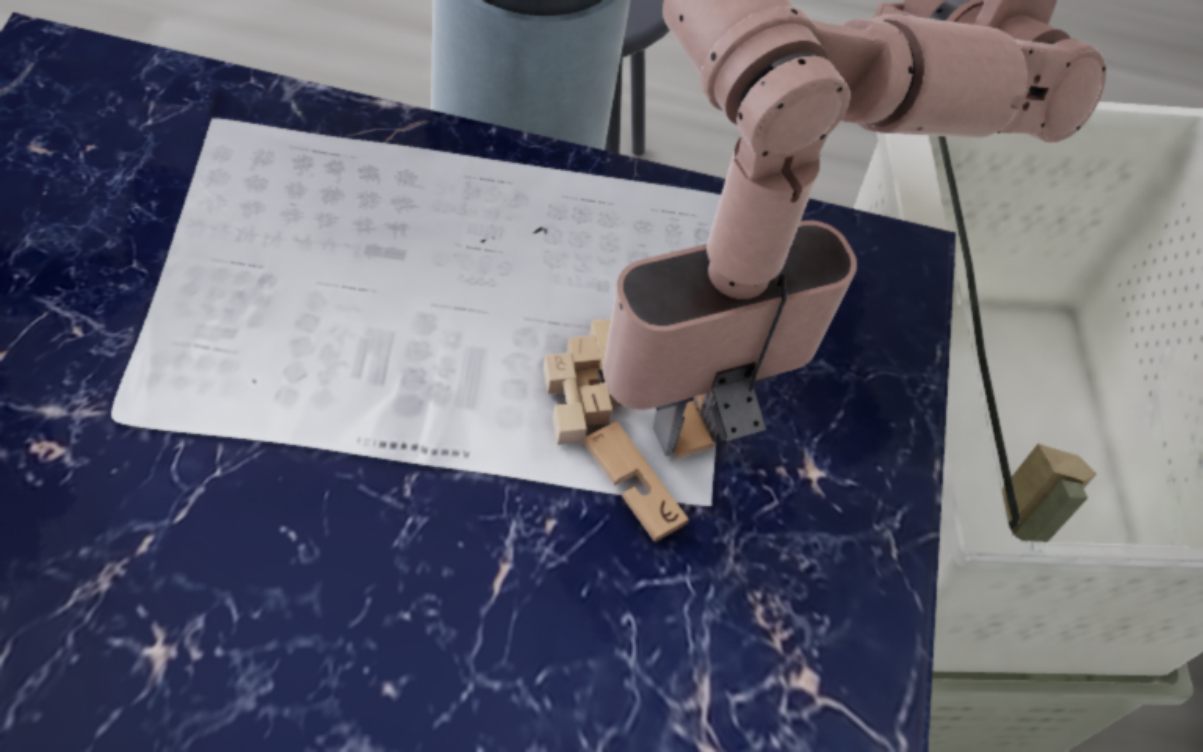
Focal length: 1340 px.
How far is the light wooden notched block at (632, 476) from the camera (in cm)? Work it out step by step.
Real size ≈ 9.2 cm
Edge pixels: (599, 429), (672, 532)
Size in pixels = √((672 − 599)² + (532 − 429)²) = 126 px
Depth = focal length × real size ÷ size in pixels = 1340 × 9.2 ÷ 126 = 97.8 cm
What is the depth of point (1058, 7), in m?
2.45
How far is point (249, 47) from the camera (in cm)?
215.8
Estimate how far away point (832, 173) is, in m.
2.16
